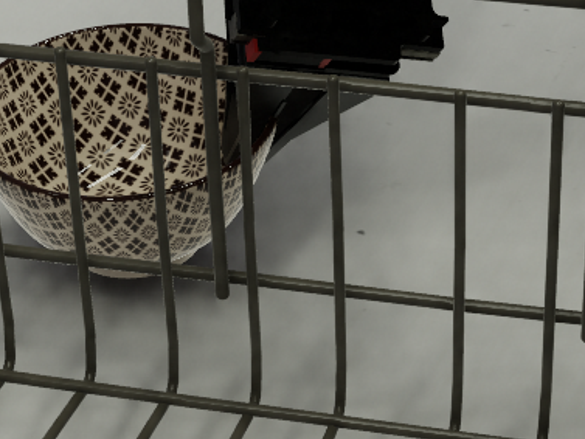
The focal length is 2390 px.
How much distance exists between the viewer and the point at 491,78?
3.367 feet

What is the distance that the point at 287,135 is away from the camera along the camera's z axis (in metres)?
0.900

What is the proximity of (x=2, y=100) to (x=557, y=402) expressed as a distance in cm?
24.1

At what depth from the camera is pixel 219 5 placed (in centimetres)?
107.7

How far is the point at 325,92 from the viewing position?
0.871 metres

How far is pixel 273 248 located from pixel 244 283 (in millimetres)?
152

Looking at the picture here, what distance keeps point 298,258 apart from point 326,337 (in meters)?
0.049

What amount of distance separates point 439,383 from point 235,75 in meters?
0.185

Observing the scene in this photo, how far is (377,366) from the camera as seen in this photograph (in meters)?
0.875

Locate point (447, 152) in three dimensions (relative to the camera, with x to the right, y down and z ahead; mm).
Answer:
(64, -27, 982)

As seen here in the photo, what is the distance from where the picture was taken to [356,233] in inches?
36.99

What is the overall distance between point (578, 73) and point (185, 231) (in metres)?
0.238

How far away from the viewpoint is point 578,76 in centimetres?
102.6

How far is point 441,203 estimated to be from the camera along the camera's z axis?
954mm

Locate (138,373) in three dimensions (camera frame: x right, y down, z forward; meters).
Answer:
(-0.056, 0.056, 0.874)

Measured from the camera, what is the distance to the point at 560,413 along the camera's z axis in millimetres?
853

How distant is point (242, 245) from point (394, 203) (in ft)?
0.216

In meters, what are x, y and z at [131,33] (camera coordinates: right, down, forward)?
(-0.063, -0.073, 0.935)
